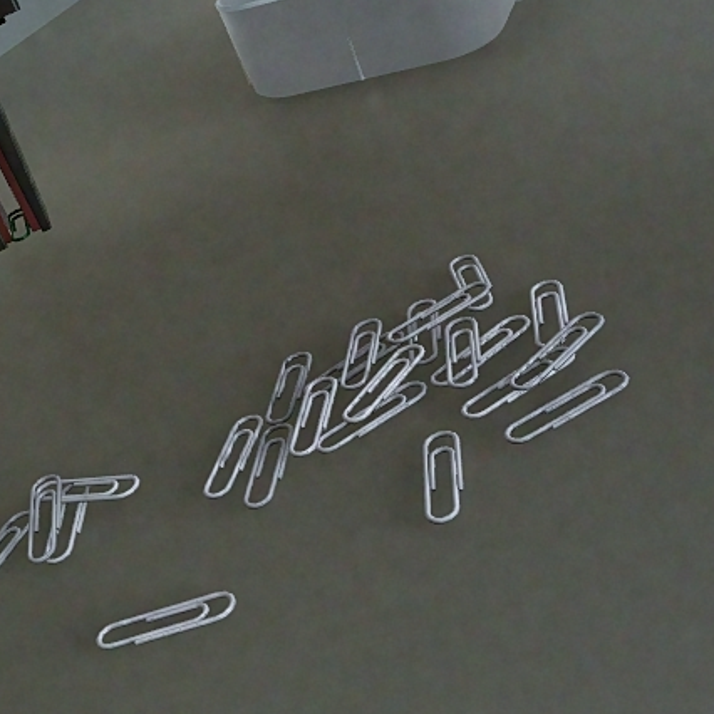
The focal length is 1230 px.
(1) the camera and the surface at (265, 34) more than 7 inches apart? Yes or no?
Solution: Yes.
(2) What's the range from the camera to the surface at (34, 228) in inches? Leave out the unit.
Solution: 16.5
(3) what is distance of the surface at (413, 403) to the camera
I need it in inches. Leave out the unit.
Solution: 11.0
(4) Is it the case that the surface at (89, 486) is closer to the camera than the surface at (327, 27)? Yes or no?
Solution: Yes.
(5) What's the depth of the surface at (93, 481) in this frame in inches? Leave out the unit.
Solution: 11.4
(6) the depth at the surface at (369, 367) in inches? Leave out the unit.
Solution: 11.6
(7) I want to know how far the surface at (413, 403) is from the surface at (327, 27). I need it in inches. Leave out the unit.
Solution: 9.1
